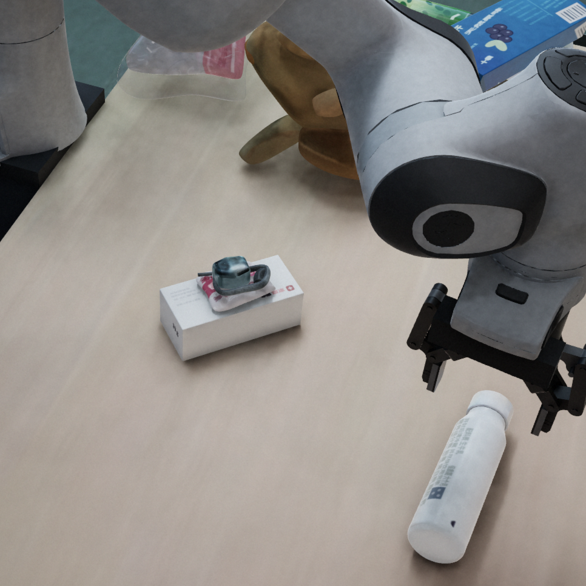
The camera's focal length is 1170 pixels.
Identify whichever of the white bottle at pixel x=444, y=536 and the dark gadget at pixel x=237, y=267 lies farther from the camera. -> The dark gadget
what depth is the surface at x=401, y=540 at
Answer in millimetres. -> 1002 millimetres
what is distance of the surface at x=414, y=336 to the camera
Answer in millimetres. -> 936 millimetres
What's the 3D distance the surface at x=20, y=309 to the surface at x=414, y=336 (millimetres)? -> 430 millimetres
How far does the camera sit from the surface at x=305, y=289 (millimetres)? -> 1207 millimetres
